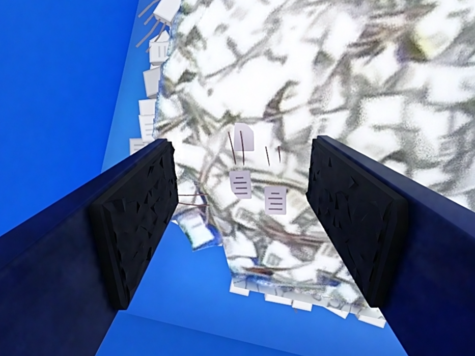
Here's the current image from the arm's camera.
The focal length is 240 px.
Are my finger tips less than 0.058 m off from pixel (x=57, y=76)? nope
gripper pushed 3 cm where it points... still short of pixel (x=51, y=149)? nope
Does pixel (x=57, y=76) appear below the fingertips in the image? Nope.
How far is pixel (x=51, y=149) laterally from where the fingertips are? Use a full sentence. Measured sideways from the fingers, the position of pixel (x=51, y=149) is 8.2 cm left.
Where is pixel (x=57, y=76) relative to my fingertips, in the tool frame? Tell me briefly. Go 7.6 cm left, 3.4 cm up and 1.9 cm forward.
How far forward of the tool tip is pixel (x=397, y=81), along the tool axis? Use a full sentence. The approach-axis offset between the TCP and pixel (x=397, y=81) is 3.0 cm.
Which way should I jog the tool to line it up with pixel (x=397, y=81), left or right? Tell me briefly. To center on pixel (x=397, y=81), the arm must translate right.
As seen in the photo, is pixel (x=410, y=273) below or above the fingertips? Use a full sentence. Pixel (x=410, y=273) appears below the fingertips in the photo.
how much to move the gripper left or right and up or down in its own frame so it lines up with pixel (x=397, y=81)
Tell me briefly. Move the gripper 7.1 cm right and 3.2 cm up.
